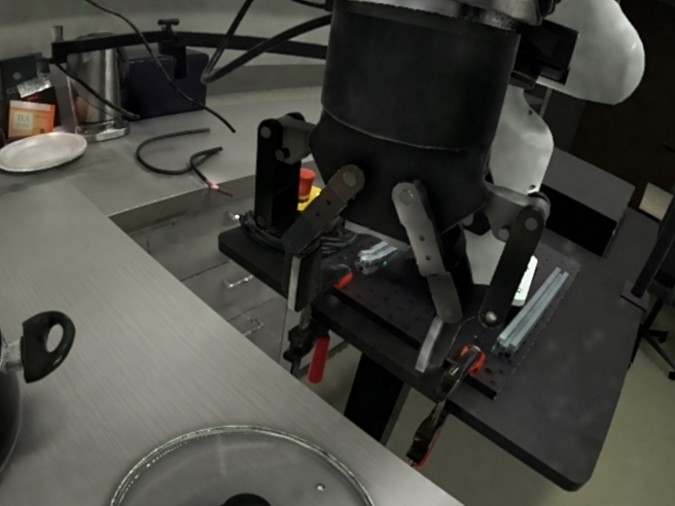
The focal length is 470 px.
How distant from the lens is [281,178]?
0.749 feet

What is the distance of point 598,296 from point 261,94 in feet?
4.475

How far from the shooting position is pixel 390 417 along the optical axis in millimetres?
656

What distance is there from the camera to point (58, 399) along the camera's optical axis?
16.57 inches

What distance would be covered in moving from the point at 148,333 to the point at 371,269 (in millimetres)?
309

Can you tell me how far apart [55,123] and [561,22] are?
1.223m

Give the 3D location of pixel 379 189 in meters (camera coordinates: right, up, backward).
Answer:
(0.018, 0.027, -0.199)

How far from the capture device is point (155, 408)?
0.444 metres

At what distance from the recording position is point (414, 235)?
0.633 ft

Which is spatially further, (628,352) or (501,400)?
(628,352)

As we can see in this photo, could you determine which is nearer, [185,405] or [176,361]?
[185,405]

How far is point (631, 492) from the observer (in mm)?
1455

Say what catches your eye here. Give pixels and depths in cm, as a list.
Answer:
- white plate (58, 149): 97.4 cm

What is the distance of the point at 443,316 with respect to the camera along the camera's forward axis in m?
0.207

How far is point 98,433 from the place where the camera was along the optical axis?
1.313ft

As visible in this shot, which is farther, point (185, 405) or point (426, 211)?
point (185, 405)

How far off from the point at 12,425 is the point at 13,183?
0.675 meters

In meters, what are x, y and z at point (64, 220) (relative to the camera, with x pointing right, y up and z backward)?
(-0.471, 0.064, -0.719)
